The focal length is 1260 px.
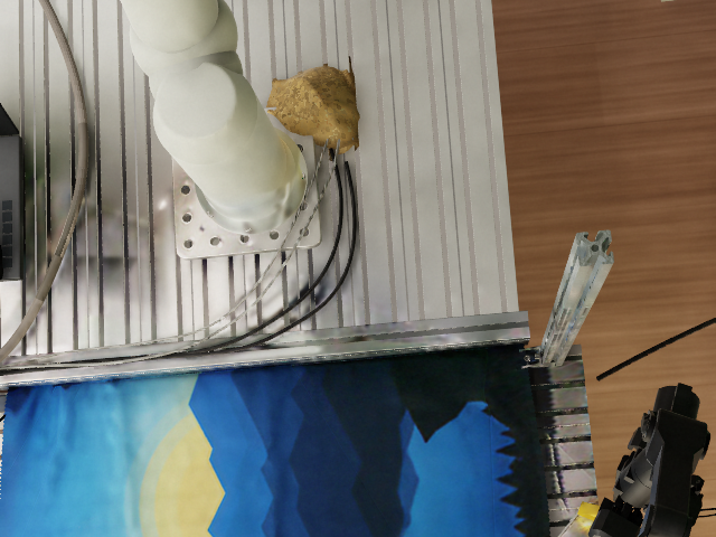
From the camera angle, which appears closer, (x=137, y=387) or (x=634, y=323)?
(x=137, y=387)

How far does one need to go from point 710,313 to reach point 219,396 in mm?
1170

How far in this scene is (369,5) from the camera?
193.2cm

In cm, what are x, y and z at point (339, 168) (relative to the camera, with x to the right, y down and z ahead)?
(-2.8, -15.0, 188.6)

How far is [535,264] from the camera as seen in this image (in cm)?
266.1

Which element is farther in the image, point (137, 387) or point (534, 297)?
point (534, 297)

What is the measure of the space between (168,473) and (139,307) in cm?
25.5

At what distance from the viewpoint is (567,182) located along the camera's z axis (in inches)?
105.82

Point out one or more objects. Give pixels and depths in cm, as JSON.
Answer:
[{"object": "thick grey cable", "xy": [83, 140], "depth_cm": 192.1}]

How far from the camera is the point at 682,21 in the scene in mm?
2731

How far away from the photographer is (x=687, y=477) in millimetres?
1475

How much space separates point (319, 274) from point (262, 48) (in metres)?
0.367

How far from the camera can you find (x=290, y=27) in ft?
6.360

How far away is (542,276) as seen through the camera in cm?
265.4

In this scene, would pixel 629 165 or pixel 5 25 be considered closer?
pixel 5 25

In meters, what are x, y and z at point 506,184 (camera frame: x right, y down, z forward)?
(0.218, -0.124, 1.855)

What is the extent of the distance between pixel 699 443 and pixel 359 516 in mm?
546

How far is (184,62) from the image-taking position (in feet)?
5.022
